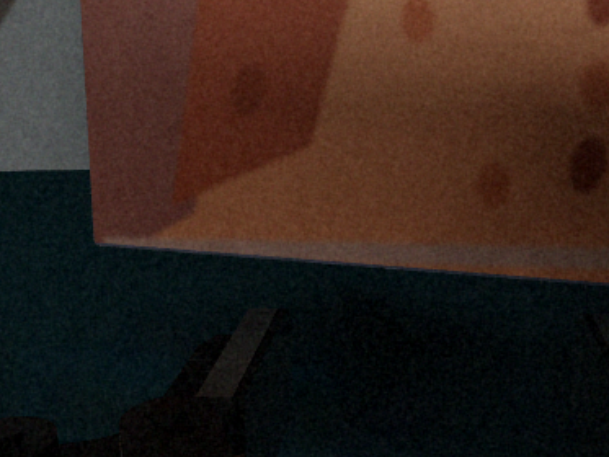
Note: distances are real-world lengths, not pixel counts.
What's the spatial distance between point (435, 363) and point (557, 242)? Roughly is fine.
0.07 m.
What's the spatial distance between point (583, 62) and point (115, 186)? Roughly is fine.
0.08 m.
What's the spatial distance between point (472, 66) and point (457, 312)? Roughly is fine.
0.07 m.
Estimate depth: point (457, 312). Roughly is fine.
0.18 m.
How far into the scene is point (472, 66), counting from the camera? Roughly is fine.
0.12 m.
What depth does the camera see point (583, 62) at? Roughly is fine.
0.11 m.
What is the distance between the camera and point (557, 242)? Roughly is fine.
0.12 m.
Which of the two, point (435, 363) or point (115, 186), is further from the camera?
Point (435, 363).
